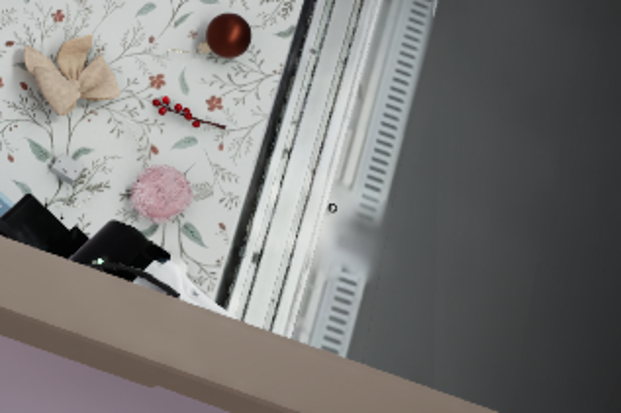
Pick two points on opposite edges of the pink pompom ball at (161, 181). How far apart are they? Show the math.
True span ≈ 5.3 cm
Opposite edges: (137, 179), (189, 184)
Span in pixels = √((189 - 137)² + (184 - 179)²) = 52 px
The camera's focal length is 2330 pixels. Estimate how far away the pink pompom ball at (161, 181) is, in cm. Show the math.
Distance = focal length · true span / span in pixels = 2330 · 5.3 / 52 = 237.5 cm
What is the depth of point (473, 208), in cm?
241.4
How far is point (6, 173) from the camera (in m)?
2.331
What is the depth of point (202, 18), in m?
2.457
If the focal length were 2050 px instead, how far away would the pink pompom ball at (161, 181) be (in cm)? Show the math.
Distance = focal length · true span / span in pixels = 2050 · 5.3 / 52 = 208.9 cm
